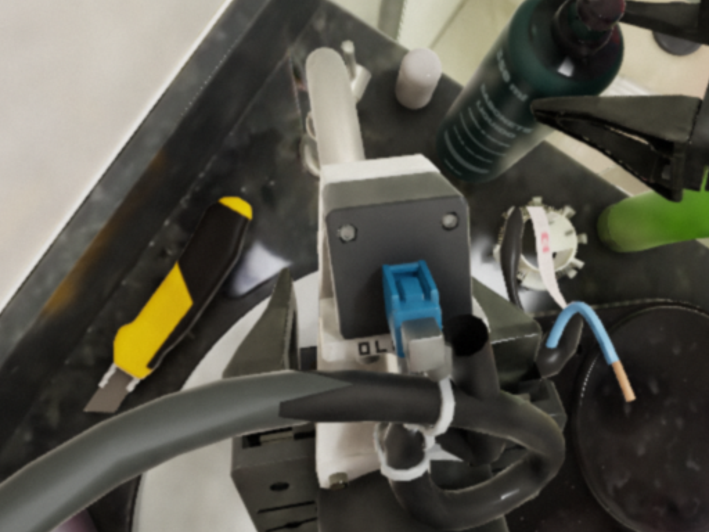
Q1. The surface at <427, 341> or the gooseneck tap spout @ <324, 75>: which one is nearer the camera?
A1. surface at <427, 341>

Q2. Depth estimate for the dark green bottle @ <526, 58>, please. Measure in inches. Just the number.
A2. 10.2

Q3. I want to know how far the small roll-on bottle @ <414, 67> is from the camera. Measure in inches. Just the number.
A3. 16.0

Q4. which is nearer, the surface at <153, 524> or the surface at <438, 142>
A4. surface at <438, 142>

Q5. Depth to the surface at <175, 330>, please. Measure in inches. Just the number.
A5. 16.7

Q6. Could you tell me how far apart the dark green bottle @ <526, 58> and the gooseneck tap spout @ <324, 75> really are? Measure in inches. Just the number.
A6. 3.6

Q7. How much is the distance from the surface at <276, 54> to the small roll-on bottle @ <414, 67>? Measure in inches. Just the number.
A7. 4.3

